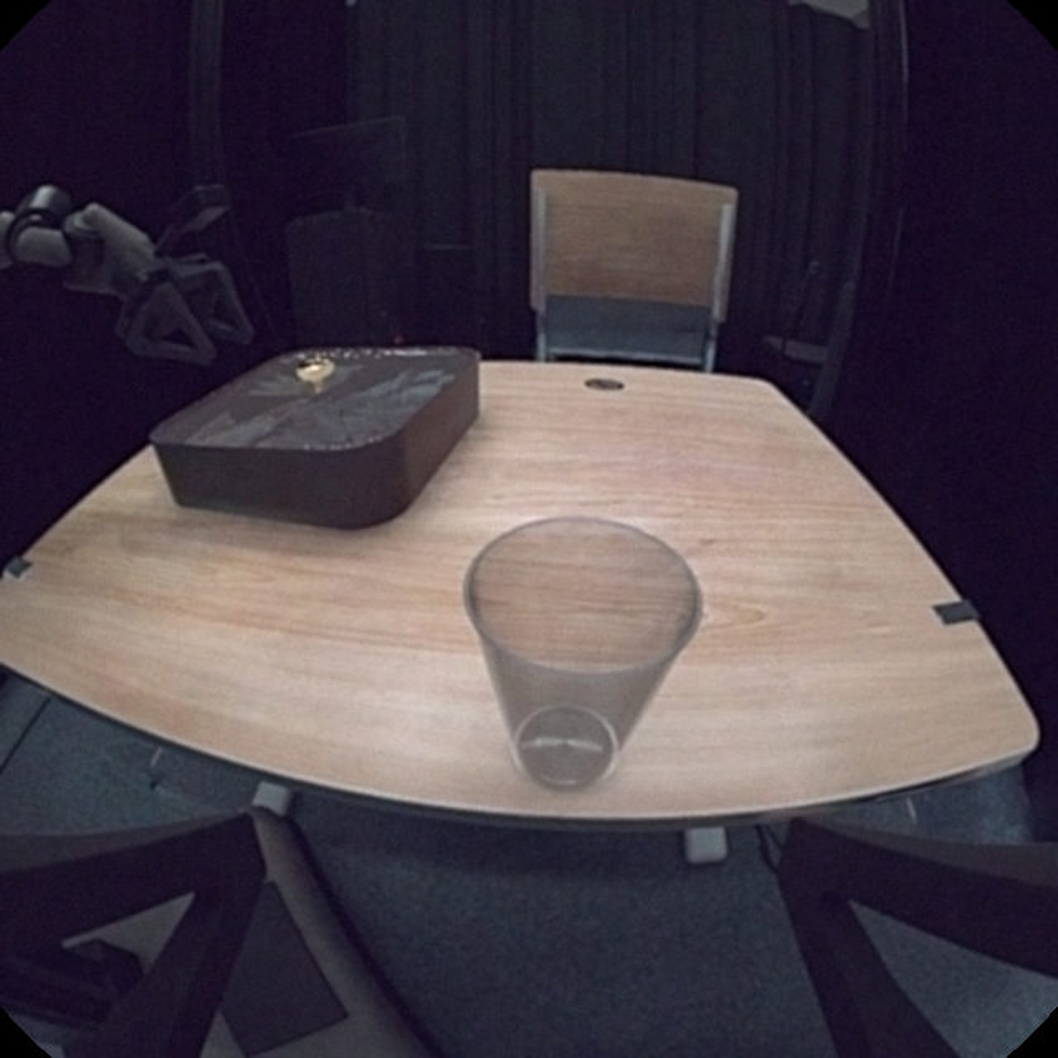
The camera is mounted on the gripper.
**Question:** From the camera's point of view, is the brown tea box at (x=354, y=485) or the clear box lid farther away?
**Answer:** clear box lid

**Question:** Before I do anything, I need to know how wide the clear cup is. Answer in inches.
**Answer:** 2.6

**Question:** How far into the scene is the clear cup, counting from the camera, in inches?
**Answer:** 7.4

